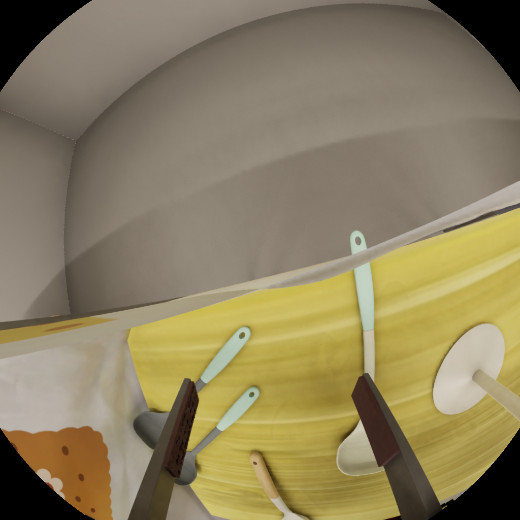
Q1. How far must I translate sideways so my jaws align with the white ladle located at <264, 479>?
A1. 3 millimeters left

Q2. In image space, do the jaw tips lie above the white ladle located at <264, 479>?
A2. Yes

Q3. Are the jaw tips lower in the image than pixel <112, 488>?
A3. No

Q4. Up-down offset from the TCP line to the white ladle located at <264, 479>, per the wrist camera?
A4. 294 millimeters down

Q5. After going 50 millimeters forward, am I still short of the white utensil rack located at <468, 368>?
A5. No

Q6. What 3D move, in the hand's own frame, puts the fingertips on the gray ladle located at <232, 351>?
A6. 45 millimeters left / 79 millimeters down / 131 millimeters forward

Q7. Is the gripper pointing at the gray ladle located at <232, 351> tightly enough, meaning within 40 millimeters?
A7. No

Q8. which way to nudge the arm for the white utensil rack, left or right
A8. Right

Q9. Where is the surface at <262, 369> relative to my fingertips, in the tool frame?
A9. 8 millimeters left / 101 millimeters down / 120 millimeters forward

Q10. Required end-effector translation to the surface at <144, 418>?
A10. 229 millimeters left / 265 millimeters down / 109 millimeters forward

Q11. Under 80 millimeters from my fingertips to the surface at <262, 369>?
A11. No

